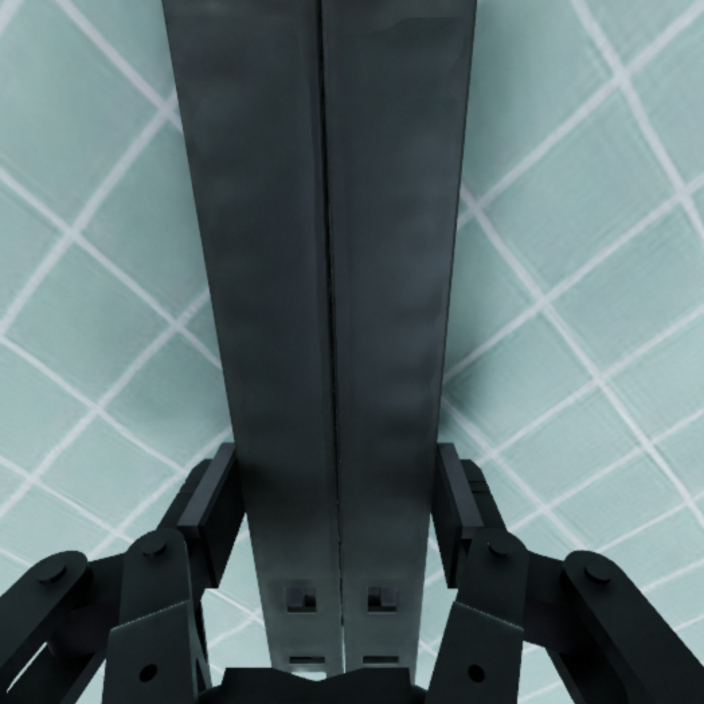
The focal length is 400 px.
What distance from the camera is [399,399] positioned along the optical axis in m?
0.11

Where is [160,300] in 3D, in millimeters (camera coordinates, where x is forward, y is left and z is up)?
(133, 63, 16)

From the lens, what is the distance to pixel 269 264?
0.10 meters

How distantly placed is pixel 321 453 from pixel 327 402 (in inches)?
0.68

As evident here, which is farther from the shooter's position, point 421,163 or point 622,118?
point 622,118

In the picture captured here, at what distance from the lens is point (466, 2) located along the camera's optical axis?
0.08 meters

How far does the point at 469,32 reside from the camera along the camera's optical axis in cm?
8.0

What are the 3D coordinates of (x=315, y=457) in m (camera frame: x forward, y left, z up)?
(0.117, 0.011, -0.032)

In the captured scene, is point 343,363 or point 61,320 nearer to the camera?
point 343,363

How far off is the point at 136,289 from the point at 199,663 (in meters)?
0.11

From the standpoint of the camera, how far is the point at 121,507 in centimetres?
16.3

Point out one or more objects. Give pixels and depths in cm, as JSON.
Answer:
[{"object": "black folded laptop stand", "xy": [266, 93], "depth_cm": 8.4}]

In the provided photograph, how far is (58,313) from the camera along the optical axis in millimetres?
134

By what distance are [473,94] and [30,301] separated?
149mm

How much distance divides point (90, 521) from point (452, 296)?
17.4cm

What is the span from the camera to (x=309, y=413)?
0.11 metres

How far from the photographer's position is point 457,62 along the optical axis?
0.268 ft

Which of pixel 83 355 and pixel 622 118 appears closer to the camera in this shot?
pixel 622 118
